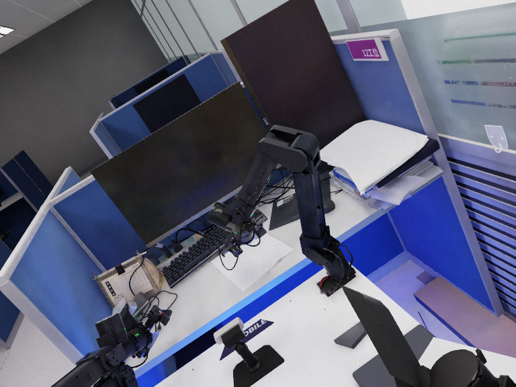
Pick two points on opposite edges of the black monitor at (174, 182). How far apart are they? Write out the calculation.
Actual size ≈ 61.6 cm
Edges: (122, 214), (265, 127)
Size in pixels = sqrt((265 - 122)^2 + (214 - 127)^2) = 167 px
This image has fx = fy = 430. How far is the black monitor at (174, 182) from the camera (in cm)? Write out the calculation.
Distance from the camera = focal length * actual size / size in pixels = 430 * 61.6 / 167 = 158.6 cm
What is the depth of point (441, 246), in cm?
171.0
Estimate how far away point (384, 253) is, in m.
2.13
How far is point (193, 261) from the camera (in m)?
1.58
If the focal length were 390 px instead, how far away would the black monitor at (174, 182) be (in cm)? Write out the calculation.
Distance from the camera = focal length * actual size / size in pixels = 390 * 61.6 / 167 = 143.9 cm
